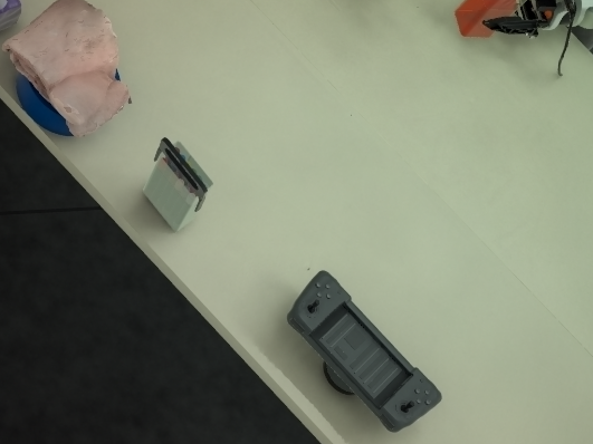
Operator: Can you tell if the dark grey game controller seen at 410,393 is more than 1.8 meters away from the camera?
Robot: yep
Operator: How far does the camera sit from the marker pen case seen at 178,196? I need it in m. Number only.
Robot: 2.46
Operator: How far away from the viewer does the pink towel seen at 56,52 sit? I need it in m. Number only.
Robot: 2.49
Operator: So how far away from us is the spot at pixel 206,3 in this picture? I need it in m. Number only.
Robot: 2.73
Operator: Can you tell how far the spot at pixel 542,341 is from the camera? I need it in m. Number only.
Robot: 2.73
Operator: What's the z-distance of the spot at pixel 384,386 from the camera? I need it in m. Number only.
Robot: 2.52
Operator: Estimate depth: the spot at pixel 475,229. I need it in m. Number only.
Robot: 2.77
